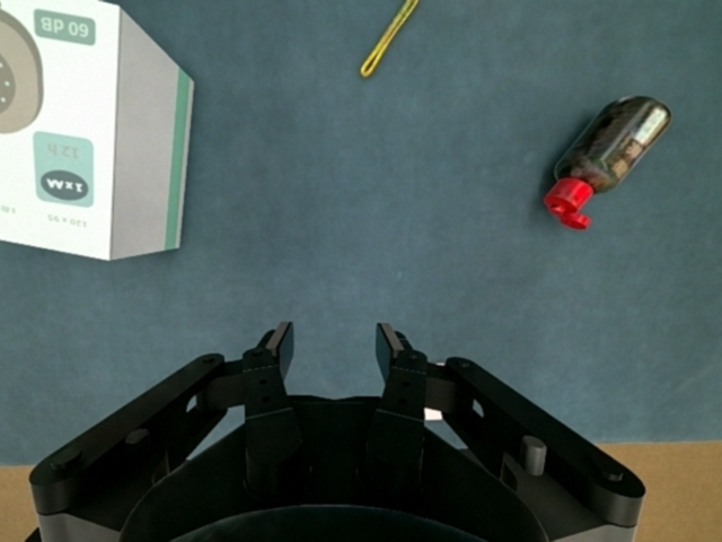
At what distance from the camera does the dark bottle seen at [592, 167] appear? 251 millimetres
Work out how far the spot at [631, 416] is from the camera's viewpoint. 366 millimetres
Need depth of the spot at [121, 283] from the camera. 257 millimetres
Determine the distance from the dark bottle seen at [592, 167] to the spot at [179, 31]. 388 millimetres
